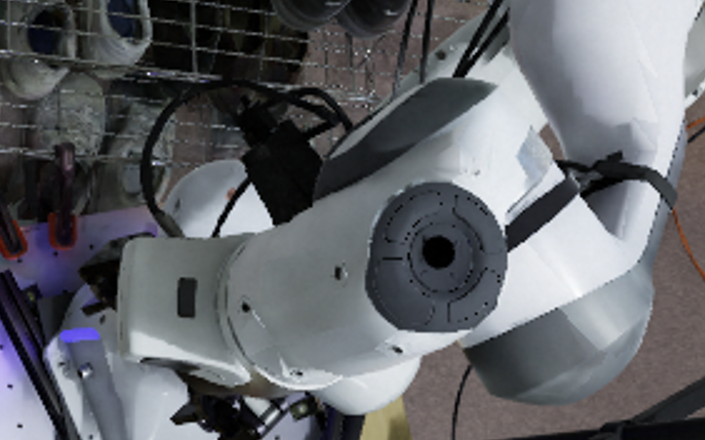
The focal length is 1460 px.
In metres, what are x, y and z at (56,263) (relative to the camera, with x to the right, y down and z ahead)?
(-0.302, 0.044, 1.474)

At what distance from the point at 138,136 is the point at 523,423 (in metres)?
0.940

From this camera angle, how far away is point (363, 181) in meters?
0.705

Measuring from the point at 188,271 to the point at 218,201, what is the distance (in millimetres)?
376

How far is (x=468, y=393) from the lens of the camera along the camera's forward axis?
266.8cm

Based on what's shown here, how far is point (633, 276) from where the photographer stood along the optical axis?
0.756 m

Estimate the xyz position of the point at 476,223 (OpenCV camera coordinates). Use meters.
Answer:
(0.055, 0.002, 0.662)

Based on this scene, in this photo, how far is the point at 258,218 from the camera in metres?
1.128

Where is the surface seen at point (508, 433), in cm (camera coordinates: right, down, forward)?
(28.8, 39.4, 270.3)

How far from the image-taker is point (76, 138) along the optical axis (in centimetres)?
221.5

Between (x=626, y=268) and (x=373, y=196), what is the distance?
0.165 m

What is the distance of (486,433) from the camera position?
267.3 cm

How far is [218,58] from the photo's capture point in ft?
7.439

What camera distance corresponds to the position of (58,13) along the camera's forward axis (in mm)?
2120

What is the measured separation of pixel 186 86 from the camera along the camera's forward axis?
2221 mm

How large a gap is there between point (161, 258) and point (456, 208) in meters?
0.171

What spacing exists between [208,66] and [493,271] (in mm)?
1592

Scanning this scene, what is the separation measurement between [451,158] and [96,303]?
0.306 m
